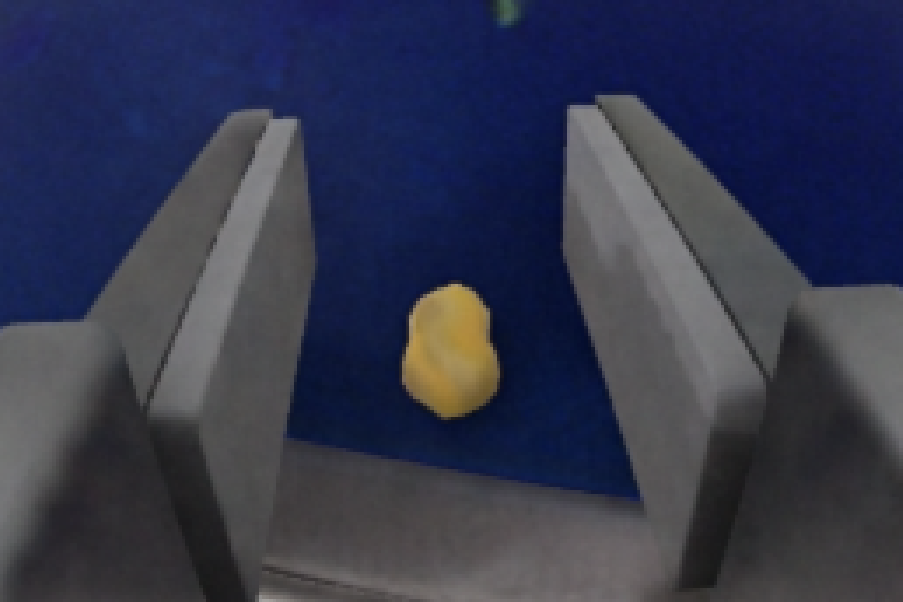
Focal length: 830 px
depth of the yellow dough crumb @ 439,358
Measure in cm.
9.0 centimeters.
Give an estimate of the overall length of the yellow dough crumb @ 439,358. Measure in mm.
15 millimeters.
